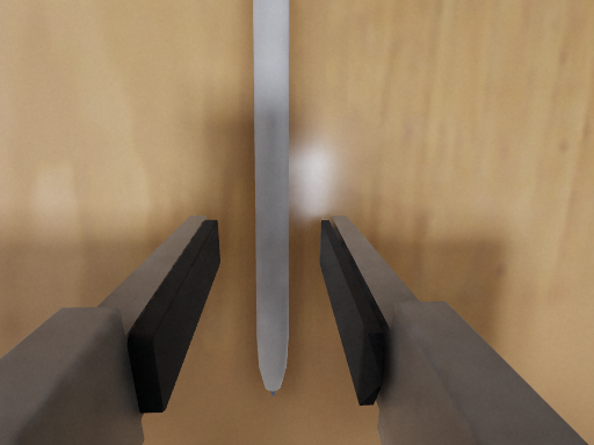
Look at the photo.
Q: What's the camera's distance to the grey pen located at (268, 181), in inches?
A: 3.2 inches
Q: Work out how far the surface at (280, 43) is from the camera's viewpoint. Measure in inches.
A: 3.1 inches
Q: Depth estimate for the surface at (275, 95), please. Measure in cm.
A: 7.9 centimetres
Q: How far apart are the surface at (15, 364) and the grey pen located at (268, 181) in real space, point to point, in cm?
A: 6.1 centimetres
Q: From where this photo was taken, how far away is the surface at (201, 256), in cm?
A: 6.2 centimetres
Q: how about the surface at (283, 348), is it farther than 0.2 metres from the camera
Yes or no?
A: no
